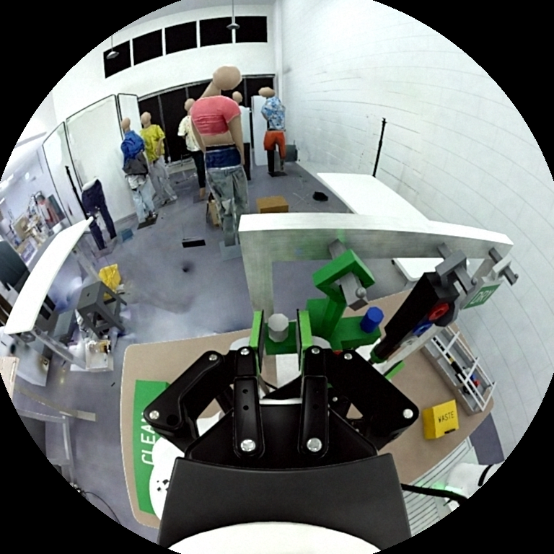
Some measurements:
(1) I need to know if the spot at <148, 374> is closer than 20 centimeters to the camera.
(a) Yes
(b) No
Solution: (b) No
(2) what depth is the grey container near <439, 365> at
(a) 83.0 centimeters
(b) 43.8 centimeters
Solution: (b) 43.8 centimeters
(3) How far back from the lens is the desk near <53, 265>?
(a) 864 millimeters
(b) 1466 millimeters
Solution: (a) 864 millimeters
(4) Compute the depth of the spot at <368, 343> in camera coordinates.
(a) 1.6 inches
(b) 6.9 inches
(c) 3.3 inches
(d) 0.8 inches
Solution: (b) 6.9 inches
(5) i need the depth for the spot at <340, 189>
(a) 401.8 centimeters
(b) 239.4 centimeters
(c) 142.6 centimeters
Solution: (c) 142.6 centimeters
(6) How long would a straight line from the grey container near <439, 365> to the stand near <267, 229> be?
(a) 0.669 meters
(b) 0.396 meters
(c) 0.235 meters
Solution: (a) 0.669 meters
